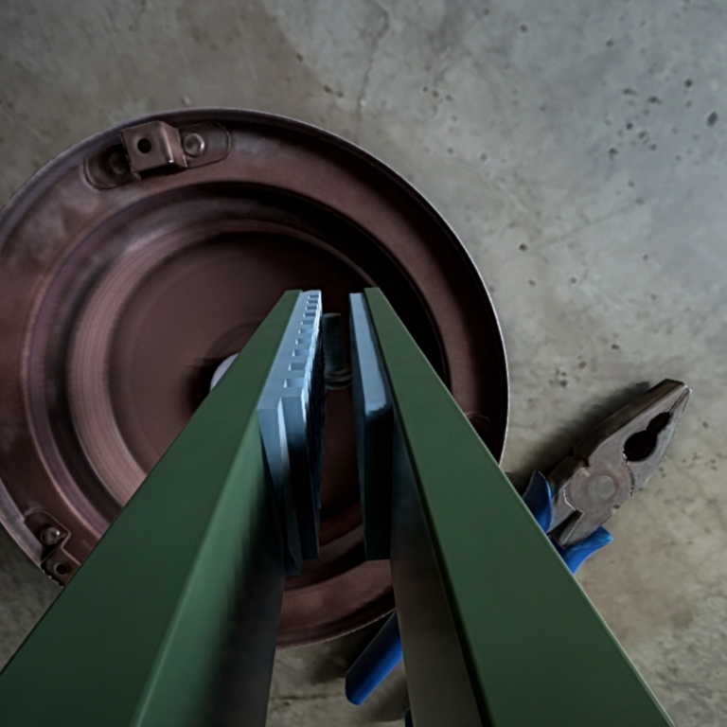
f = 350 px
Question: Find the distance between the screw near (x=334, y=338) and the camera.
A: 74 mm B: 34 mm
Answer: A

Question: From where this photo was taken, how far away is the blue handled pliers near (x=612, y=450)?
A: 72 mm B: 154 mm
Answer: B

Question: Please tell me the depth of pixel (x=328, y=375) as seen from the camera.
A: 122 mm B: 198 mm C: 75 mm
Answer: C

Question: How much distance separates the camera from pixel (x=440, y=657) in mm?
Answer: 19 mm

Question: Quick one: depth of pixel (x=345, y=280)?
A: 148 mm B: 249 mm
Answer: A

